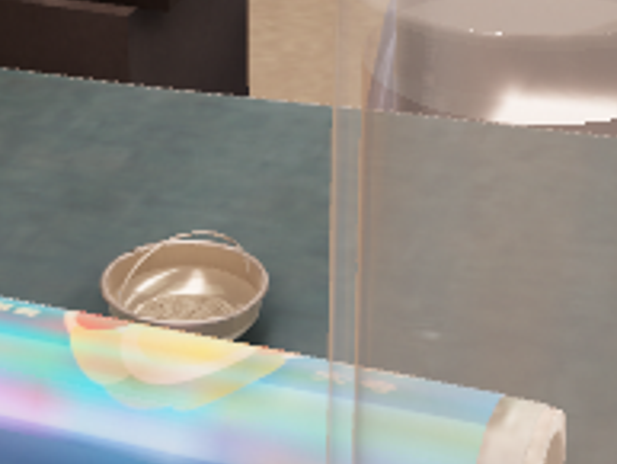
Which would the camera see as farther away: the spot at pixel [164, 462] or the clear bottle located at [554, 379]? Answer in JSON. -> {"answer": "spot at pixel [164, 462]"}
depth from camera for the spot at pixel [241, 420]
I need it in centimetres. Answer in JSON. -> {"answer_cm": 47.6}
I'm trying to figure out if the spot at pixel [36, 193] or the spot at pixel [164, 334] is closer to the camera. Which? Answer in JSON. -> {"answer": "spot at pixel [164, 334]"}
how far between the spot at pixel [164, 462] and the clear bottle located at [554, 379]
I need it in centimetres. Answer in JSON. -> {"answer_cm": 17.6}
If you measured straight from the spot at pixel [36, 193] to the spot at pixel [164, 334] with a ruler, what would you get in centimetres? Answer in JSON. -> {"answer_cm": 18.2}
